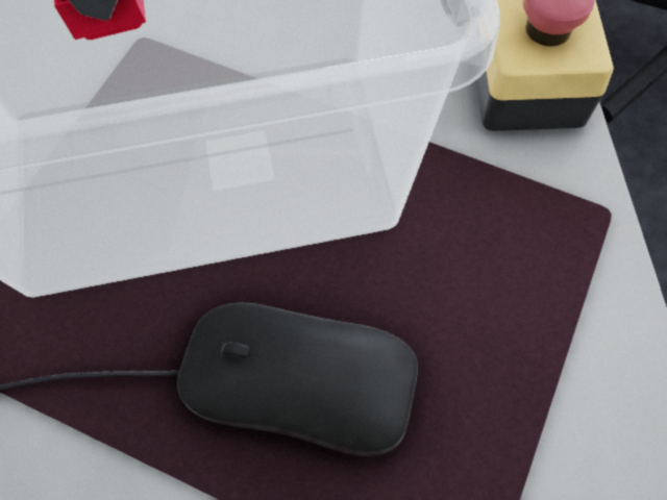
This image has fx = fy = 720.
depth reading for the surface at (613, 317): 41.8 centimeters
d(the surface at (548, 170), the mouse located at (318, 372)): 21.2 centimeters
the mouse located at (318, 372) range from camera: 36.1 centimeters
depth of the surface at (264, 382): 36.4 centimeters
